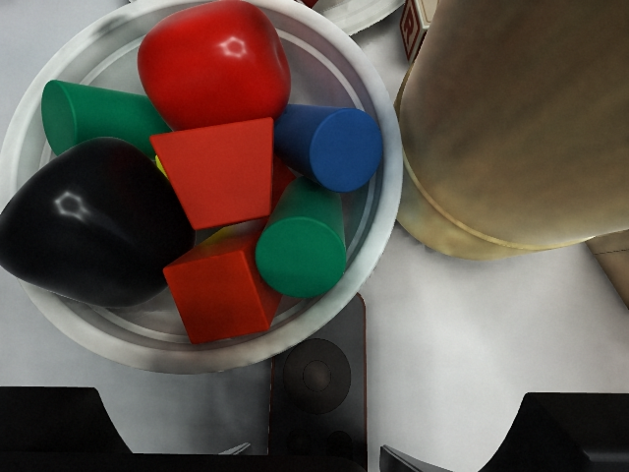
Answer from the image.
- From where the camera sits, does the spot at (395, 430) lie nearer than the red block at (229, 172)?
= no
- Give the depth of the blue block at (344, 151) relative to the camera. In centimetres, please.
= 10.8
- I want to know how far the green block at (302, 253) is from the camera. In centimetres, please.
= 9.7
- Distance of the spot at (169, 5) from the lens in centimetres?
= 13.2
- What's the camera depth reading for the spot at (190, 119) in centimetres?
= 12.2
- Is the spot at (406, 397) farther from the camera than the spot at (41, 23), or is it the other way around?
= spot at (41, 23)
